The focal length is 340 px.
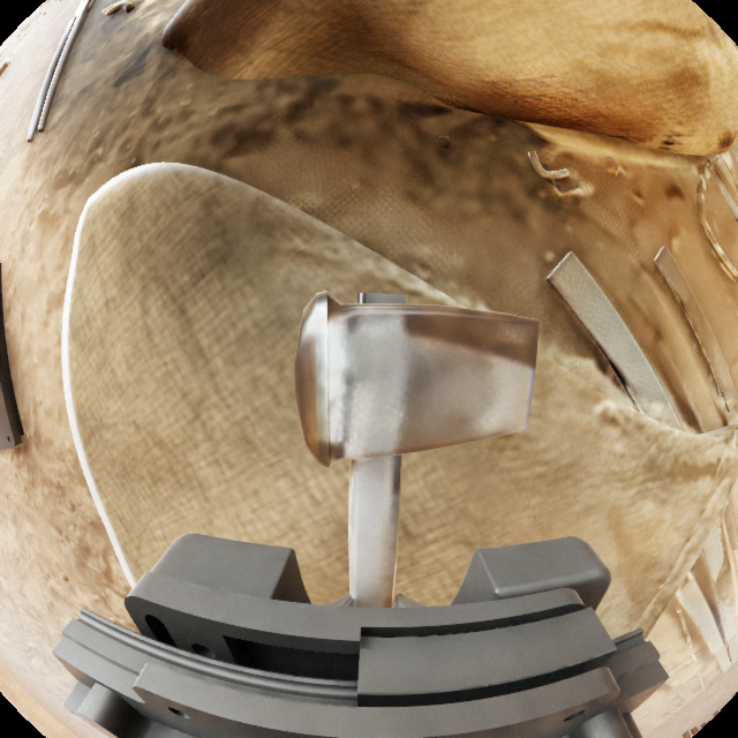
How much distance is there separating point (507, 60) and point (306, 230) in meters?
0.150

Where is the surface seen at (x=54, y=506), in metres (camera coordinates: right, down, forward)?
(-0.315, 0.138, 0.213)

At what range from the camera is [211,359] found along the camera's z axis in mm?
169

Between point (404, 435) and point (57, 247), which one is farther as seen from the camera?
point (57, 247)

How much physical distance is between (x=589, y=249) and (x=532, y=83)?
0.341ft

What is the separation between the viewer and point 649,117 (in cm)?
11.6

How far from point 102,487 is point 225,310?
179 millimetres

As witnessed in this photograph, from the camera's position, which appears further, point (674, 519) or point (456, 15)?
point (674, 519)

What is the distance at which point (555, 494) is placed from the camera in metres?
0.159

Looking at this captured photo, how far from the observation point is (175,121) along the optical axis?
0.163 metres

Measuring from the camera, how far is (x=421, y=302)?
158 mm

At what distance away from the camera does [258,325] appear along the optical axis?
6.53 inches

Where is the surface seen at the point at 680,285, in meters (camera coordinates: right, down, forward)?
(0.212, -0.057, 0.155)

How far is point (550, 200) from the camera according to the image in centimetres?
16.1

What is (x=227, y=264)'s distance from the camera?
6.37 inches

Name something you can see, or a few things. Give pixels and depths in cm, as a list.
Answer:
- long thin strip (687,300): 15.6 cm
- hammer (401,392): 9.8 cm

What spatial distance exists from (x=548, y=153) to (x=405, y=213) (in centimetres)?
10.0

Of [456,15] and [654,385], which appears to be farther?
[654,385]
